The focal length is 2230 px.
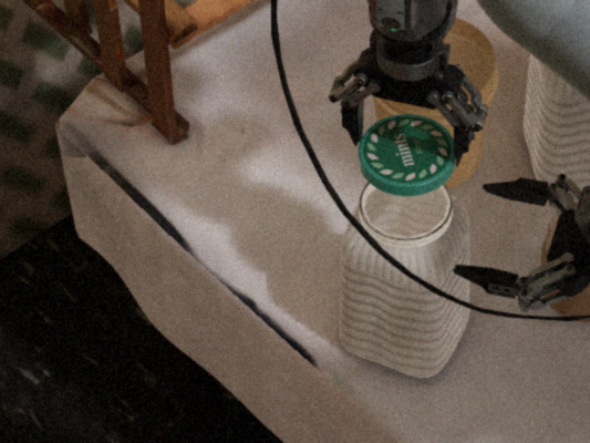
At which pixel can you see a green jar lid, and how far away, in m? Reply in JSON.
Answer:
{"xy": [414, 143], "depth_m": 2.005}

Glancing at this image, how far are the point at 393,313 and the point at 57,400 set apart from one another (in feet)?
2.440

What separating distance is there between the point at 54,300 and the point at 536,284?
3.249ft

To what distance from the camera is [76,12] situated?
2.452 meters

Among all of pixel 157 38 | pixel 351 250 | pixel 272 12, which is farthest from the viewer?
pixel 157 38

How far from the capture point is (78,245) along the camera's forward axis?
2.871 m

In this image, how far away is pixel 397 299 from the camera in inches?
81.88

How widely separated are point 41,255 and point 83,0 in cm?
52.2

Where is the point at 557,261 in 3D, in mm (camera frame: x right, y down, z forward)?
(233, 36, 1987)

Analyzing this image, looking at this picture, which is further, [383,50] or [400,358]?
[400,358]

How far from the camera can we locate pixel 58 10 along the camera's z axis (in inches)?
97.54

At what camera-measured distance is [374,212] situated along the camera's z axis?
215.0cm

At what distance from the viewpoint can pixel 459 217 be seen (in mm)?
2068

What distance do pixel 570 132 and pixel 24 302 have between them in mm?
873

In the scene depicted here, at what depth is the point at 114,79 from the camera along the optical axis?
7.911 feet

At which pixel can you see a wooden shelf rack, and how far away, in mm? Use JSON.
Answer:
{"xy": [207, 13], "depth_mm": 2283}

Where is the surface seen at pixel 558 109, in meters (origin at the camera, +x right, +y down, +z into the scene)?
(0.260, -0.111, 2.204)

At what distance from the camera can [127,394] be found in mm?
2725

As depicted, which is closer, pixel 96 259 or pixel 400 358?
pixel 400 358
